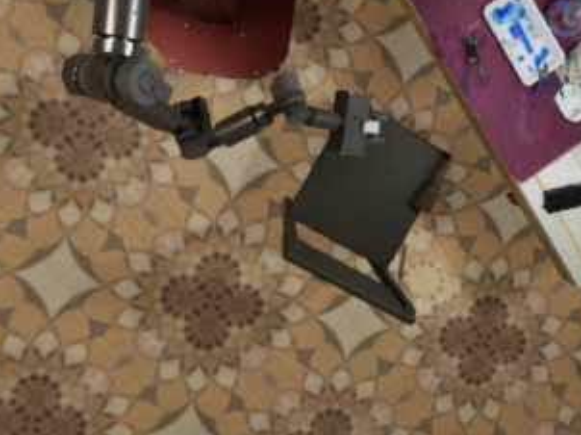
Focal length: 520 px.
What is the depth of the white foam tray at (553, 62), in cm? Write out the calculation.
True span ≈ 16.1 cm
Edge pixels: (502, 47), (546, 21)
Apparent span = √((546 - 502)² + (47 - 21)²) = 51 px
Distance from the camera = focal length · true span / apparent span = 520 · 16.1 / 51 = 164.2 cm
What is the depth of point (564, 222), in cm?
168.5
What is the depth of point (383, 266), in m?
1.950
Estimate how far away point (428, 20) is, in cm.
156.5
